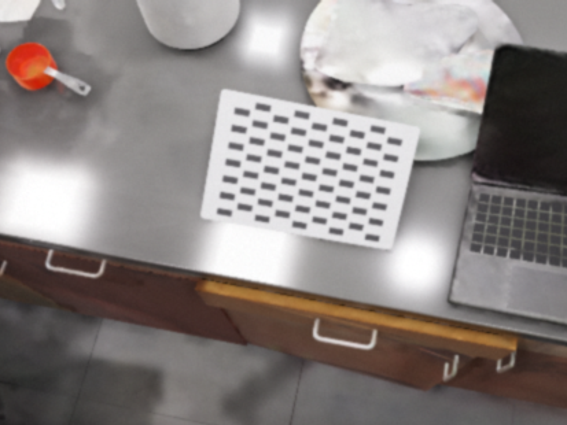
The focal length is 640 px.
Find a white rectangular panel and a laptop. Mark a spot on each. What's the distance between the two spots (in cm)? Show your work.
White rectangular panel: pixel (328, 156), depth: about 98.5 cm
Laptop: pixel (542, 107), depth: about 94.2 cm
Difference in the image plane: about 32.3 cm
Depth difference = 98.5 - 94.2 = 4.3 cm
Straight-line distance = sqrt(difference in the image plane^2 + depth difference^2) = sqrt(32.3^2 + 4.3^2) = 32.6 cm
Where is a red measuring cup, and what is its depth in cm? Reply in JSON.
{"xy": [22, 58], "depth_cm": 108.6}
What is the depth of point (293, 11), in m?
1.12
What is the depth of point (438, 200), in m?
1.01
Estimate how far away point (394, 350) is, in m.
1.28
